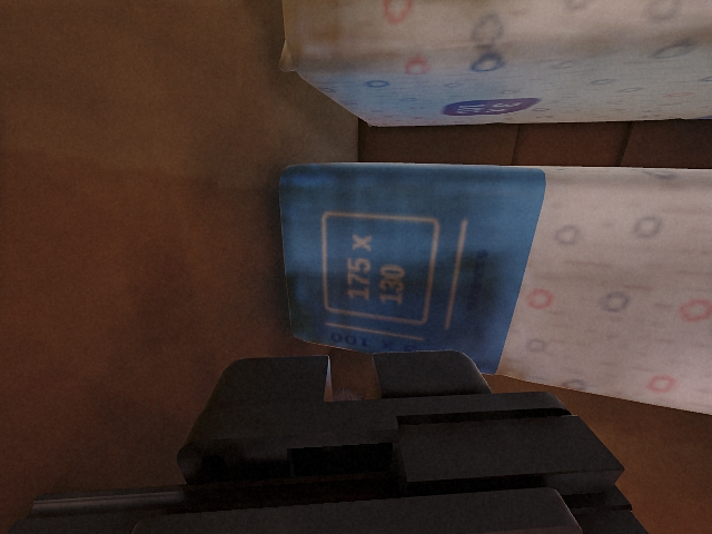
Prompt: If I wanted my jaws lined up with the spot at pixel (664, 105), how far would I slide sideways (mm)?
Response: That's 160 mm right.

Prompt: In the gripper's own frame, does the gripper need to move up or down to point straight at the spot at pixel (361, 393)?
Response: Move the gripper down.

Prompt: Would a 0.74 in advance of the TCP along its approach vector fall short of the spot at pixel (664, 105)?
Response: yes

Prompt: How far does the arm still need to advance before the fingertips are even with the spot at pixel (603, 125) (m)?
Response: The spot at pixel (603, 125): 0.100 m.

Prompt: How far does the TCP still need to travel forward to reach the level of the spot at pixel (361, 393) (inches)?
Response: About 0.5 in.

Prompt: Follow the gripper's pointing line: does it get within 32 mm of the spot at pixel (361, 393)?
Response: yes

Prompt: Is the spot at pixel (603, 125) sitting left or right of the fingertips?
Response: The spot at pixel (603, 125)? right.

